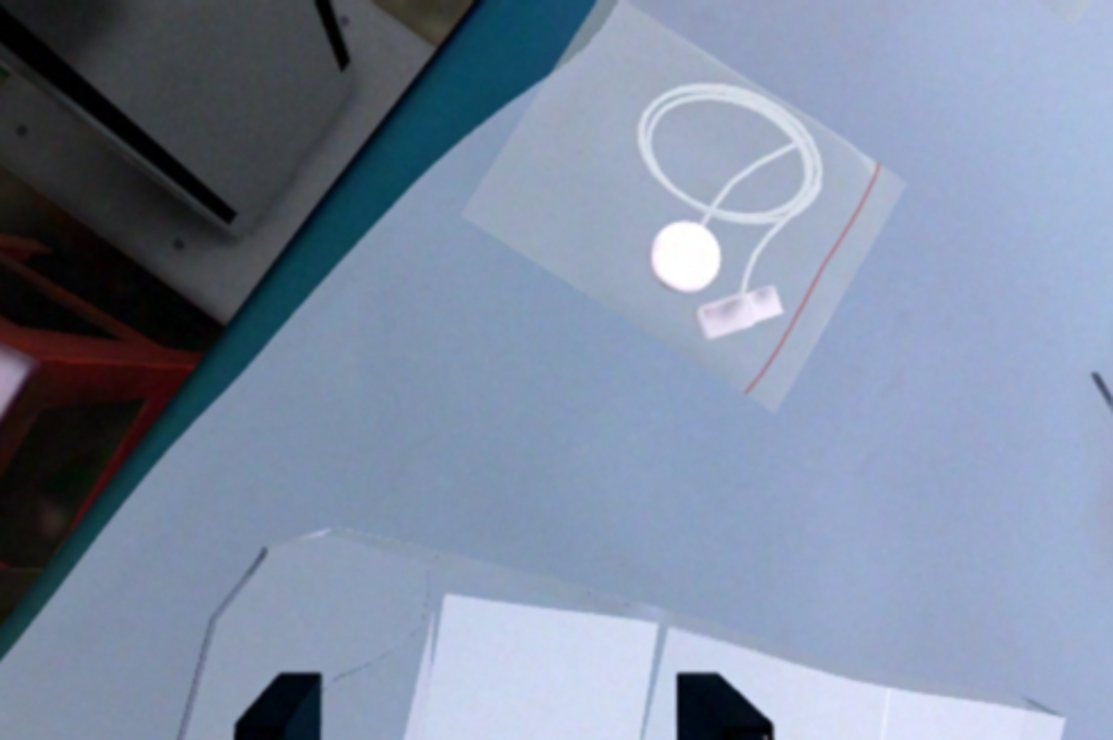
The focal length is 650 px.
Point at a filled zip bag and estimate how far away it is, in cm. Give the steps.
Pixel: (621, 191)
Opposite edges: (533, 102), (842, 296)
Size in pixels = sqrt((842 - 533)**2 + (296 - 102)**2) = 365 px
True size ~ 14.8 cm
Distance from the camera = focal length * true size / size in pixels = 650 * 14.8 / 365 = 26.4 cm
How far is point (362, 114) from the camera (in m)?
0.722
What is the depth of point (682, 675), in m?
0.111
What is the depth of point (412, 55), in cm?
72.4
